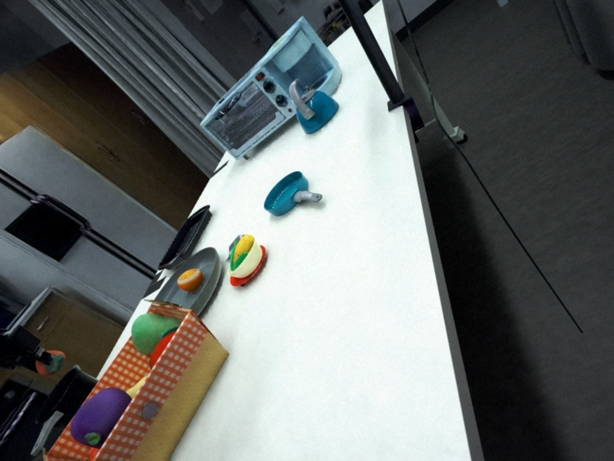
the small blue pan at (297, 182) z distance from camera	81.1 cm.
lens-to-light blue toaster oven at (302, 50) distance	102.4 cm.
the blue kettle at (316, 120) z distance from camera	94.0 cm.
straight-line distance the black grill tray at (179, 246) to the blue kettle at (316, 120)	59.4 cm.
which nearer the black grill tray at (179, 246) vs the cream bowl at (244, 272)	The cream bowl.
